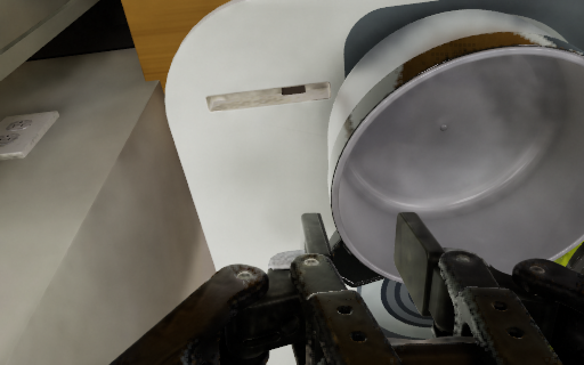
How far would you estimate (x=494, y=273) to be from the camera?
130 mm

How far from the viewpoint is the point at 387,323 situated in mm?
340

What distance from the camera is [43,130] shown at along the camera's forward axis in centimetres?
64.8

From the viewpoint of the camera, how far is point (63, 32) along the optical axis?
1057 mm

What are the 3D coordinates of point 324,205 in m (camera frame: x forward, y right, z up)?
(0.271, 0.019, -0.014)

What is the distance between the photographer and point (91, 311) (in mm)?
473

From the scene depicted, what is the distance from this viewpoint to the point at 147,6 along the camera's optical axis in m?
0.691

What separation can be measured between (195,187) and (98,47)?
80.4 centimetres

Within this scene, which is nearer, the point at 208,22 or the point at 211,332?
the point at 211,332

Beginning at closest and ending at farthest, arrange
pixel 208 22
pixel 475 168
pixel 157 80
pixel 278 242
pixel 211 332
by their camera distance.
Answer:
pixel 211 332 → pixel 208 22 → pixel 475 168 → pixel 278 242 → pixel 157 80

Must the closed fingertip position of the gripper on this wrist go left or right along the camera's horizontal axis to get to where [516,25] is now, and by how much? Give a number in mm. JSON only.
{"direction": "right", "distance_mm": 61}

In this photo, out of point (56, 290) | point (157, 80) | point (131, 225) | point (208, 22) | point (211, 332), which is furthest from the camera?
point (157, 80)

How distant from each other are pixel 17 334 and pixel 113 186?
0.725ft

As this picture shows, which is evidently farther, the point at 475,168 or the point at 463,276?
the point at 475,168

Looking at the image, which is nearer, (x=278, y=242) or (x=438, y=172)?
(x=438, y=172)

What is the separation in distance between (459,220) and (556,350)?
0.138 meters

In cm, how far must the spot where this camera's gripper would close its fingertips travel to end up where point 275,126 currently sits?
8.8

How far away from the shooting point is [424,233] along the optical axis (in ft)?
0.488

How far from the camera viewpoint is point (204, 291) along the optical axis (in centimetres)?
11.1

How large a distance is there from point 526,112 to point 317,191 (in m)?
0.116

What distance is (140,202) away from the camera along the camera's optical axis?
630 millimetres

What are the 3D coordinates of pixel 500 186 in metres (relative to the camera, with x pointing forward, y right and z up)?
(0.256, 0.117, -0.002)

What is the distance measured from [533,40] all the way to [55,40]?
1082mm

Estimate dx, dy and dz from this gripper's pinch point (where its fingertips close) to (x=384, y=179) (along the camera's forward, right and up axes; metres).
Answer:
(0.082, 0.027, 0.022)

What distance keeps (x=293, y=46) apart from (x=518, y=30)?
0.309 ft

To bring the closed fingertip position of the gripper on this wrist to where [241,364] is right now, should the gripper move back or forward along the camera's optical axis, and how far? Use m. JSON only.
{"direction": "back", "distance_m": 0.052}

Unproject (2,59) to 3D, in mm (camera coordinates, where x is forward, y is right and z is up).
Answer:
(563, -357, 151)
